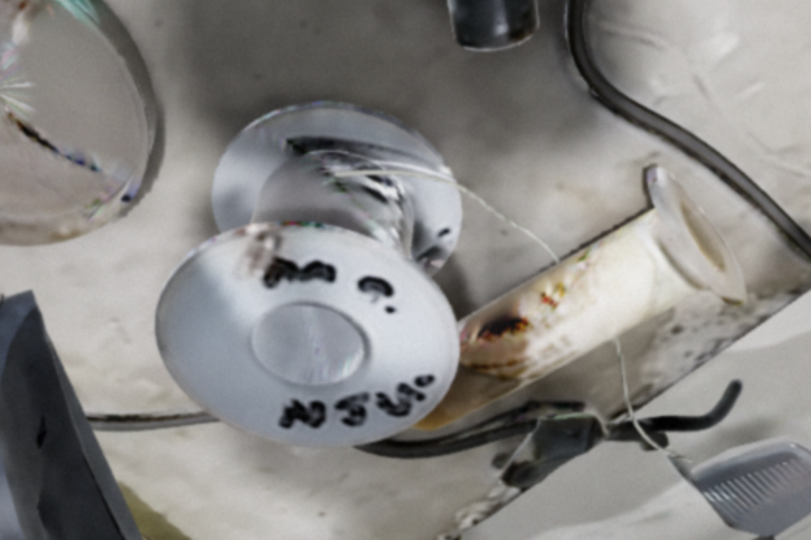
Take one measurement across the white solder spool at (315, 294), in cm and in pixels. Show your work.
Physical size: about 6.5 cm
Edges: (212, 415), (438, 151)
Apparent size = sqrt((438 - 212)^2 + (415 - 151)^2) = 348 px
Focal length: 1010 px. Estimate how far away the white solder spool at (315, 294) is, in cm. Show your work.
Distance = focal length * physical size / apparent size = 1010 * 6.5 / 348 = 18.9 cm
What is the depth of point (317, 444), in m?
0.19
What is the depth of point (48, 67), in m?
0.18
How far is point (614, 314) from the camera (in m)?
0.20
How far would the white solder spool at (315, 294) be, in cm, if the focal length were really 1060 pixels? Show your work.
Distance = focal length * physical size / apparent size = 1060 * 6.5 / 348 = 19.8 cm
